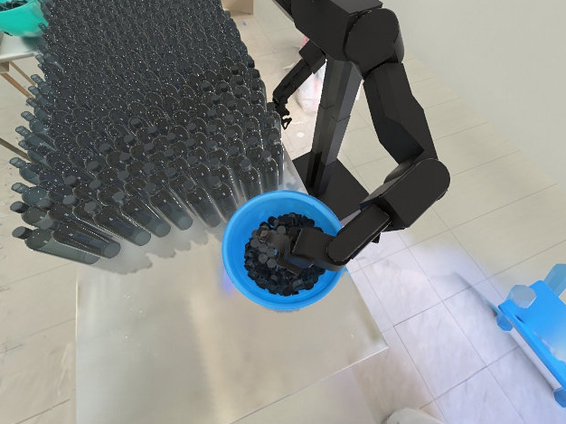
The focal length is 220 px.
nearer the camera, the surface at (x=283, y=209) or the surface at (x=306, y=57):
The surface at (x=283, y=209).
range the surface at (x=382, y=37) to the surface at (x=301, y=163):
117.8 cm.
which nearer the surface at (x=382, y=37) vs the surface at (x=268, y=212):
The surface at (x=382, y=37).
the surface at (x=301, y=163) z-depth:
167.6 cm.
the surface at (x=305, y=302) camera depth:
52.2 cm.
